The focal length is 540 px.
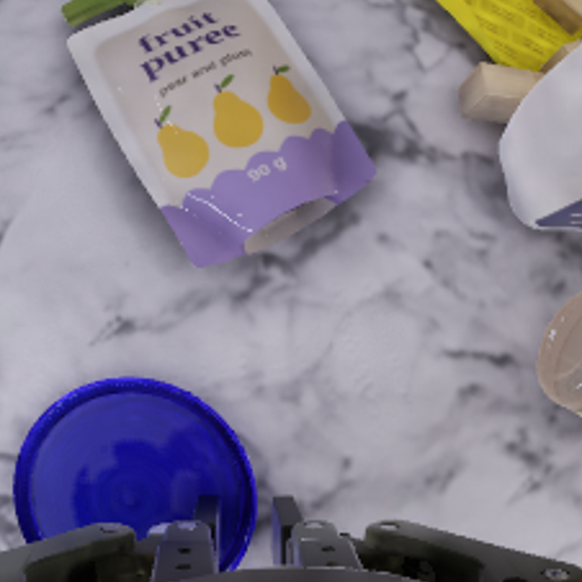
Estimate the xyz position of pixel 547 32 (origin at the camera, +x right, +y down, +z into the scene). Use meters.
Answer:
(0.124, -0.123, 0.221)

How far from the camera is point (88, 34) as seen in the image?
18.4cm

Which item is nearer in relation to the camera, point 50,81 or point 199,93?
point 199,93

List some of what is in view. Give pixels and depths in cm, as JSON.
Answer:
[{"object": "fruit puree pouch", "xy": [191, 60], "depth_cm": 17.6}]

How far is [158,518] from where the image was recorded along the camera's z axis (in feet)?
0.568

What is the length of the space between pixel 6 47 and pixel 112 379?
0.150m

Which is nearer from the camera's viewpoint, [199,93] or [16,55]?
[199,93]

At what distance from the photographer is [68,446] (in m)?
0.173

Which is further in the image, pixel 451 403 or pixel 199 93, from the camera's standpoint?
pixel 451 403

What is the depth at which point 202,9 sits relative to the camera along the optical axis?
0.189m

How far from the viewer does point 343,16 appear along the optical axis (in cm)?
21.2

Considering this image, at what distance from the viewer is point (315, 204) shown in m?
0.190

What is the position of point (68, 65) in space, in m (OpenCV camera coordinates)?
(-0.088, -0.094, 0.196)

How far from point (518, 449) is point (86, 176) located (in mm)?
197

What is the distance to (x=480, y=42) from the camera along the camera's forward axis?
0.210 metres

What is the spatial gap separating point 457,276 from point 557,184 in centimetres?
5.5

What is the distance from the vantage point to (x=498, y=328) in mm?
201

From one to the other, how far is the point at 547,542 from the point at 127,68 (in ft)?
0.808
